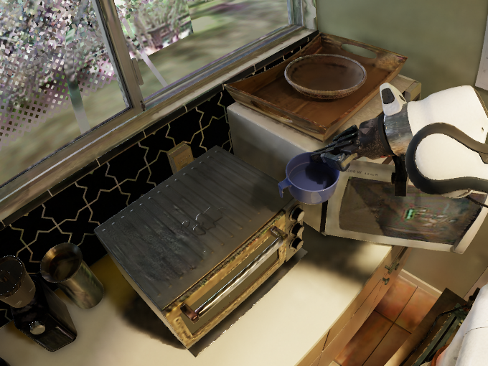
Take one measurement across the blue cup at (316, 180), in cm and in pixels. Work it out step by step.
Real size ≈ 10.6 cm
Edge pixels: (285, 171), (336, 186)
Size in the image = √((336 - 285)² + (186 - 171)²) = 53 px
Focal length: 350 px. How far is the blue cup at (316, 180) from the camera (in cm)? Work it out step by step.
Depth = focal length × real size / size in the image = 350 × 10.6 / 53 = 70.0 cm
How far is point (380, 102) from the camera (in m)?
0.945
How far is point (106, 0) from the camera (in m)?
0.818
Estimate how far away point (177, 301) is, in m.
0.633
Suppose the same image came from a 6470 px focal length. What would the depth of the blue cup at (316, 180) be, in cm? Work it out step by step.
Depth = focal length × real size / size in the image = 6470 × 10.6 / 53 = 1294.0 cm
